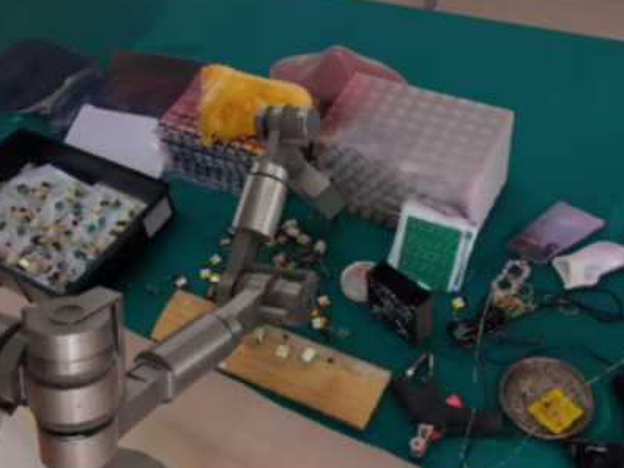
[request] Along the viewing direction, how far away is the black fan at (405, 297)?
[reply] about 1.24 m
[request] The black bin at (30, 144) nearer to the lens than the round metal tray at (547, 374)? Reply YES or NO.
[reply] NO
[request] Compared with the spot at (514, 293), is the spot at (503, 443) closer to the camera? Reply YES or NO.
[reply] YES
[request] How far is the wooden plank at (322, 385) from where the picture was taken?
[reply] about 1.26 m
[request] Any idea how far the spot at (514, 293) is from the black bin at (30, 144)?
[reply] about 1.17 m
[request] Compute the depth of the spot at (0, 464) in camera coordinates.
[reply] about 1.17 m
